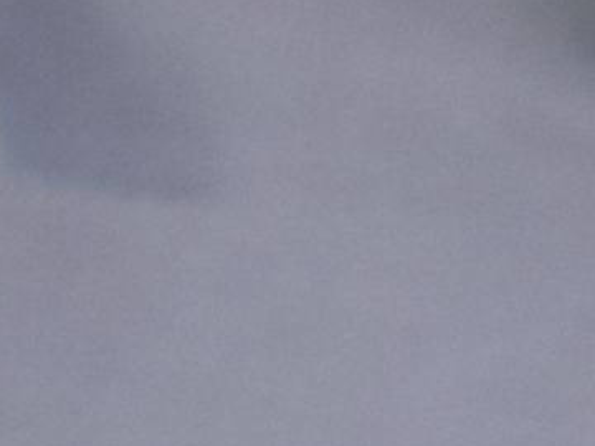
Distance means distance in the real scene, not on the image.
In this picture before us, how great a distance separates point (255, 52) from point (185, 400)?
28mm

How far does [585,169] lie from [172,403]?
3.7cm

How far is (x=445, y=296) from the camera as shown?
0.373 ft

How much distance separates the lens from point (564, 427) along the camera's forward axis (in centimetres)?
11.5

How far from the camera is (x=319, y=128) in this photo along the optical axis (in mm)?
112

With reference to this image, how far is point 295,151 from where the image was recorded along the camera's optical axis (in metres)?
0.112

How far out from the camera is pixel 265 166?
11.2 centimetres

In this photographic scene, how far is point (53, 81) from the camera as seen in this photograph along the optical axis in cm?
11.2

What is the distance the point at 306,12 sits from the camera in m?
0.110

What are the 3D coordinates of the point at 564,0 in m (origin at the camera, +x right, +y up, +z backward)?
(0.020, 0.017, -0.109)

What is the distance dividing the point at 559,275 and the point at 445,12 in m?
0.022

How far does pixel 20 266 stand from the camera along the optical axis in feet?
0.375

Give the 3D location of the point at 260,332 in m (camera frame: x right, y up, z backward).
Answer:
(-0.003, -0.009, -0.115)

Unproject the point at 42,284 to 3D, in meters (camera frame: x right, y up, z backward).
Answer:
(-0.020, -0.005, -0.114)

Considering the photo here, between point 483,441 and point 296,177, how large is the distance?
0.026 meters

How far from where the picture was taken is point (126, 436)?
4.58 inches
